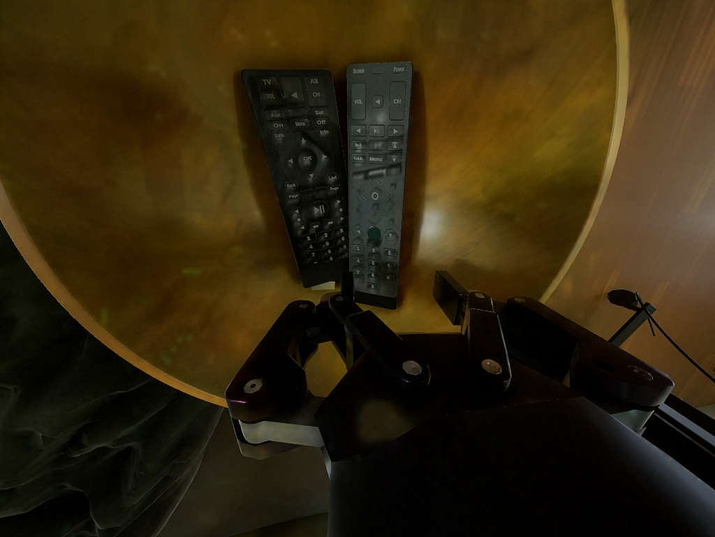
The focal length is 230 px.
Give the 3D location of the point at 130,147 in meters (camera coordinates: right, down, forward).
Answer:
(-0.121, -0.064, 0.123)

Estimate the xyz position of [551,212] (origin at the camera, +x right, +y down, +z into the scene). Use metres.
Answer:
(0.128, -0.037, 0.154)

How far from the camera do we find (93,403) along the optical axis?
0.473 ft

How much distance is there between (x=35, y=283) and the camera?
0.139 m

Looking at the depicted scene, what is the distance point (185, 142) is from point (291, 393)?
6.52 inches

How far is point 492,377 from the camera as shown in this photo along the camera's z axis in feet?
0.228

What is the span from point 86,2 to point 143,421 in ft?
0.795

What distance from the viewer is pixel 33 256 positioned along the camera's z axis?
3.67 inches

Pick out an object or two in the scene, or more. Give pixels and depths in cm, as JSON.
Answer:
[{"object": "black remote control", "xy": [371, 252], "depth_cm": 20.1}]

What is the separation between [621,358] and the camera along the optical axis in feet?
0.267

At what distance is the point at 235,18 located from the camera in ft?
0.406

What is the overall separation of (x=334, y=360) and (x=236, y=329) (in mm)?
82

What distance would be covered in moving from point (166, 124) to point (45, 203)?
7.1 centimetres

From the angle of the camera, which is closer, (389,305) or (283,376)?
(283,376)

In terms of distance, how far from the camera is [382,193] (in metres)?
0.182

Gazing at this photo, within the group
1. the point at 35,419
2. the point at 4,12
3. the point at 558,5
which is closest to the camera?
the point at 4,12

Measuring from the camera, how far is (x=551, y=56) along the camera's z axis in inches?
4.79

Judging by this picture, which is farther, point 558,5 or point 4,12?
point 558,5
